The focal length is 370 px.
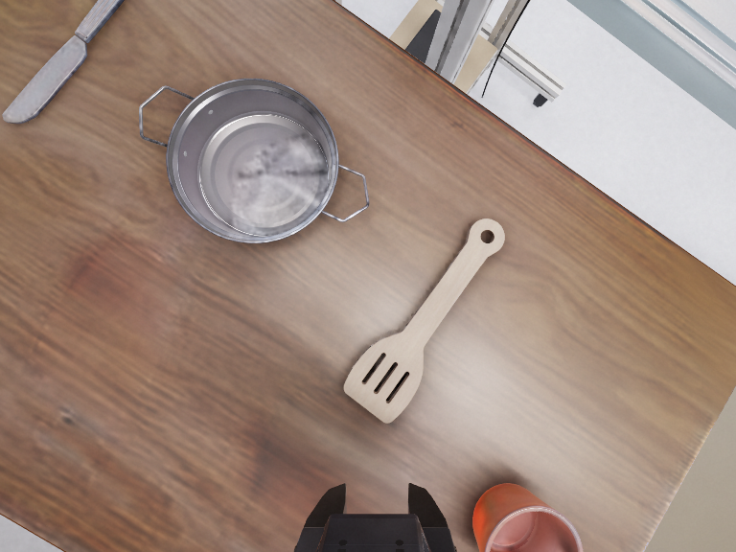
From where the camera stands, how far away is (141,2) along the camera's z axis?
0.254 meters

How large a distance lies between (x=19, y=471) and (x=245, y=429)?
0.445 ft

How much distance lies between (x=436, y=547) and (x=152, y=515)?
0.668ft

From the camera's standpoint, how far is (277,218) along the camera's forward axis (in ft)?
0.820

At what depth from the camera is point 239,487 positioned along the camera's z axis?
0.242m

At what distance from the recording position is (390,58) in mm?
260

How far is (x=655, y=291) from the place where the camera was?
260mm

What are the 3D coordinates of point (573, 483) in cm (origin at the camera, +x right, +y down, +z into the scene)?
(14.5, 14.6, 25.1)

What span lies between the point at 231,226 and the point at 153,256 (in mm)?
53

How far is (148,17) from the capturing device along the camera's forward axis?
25.4 centimetres

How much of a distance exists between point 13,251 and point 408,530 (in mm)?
286

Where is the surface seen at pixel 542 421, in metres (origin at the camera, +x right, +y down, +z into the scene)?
(0.124, 0.102, 0.252)

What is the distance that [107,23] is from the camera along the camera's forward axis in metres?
0.253

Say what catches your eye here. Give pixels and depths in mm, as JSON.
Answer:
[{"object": "slotted wooden utensil", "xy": [425, 323], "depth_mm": 243}, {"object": "silver pot", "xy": [234, 160], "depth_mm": 251}, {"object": "silver knife", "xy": [24, 105], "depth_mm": 246}]

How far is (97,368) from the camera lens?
24.3 centimetres
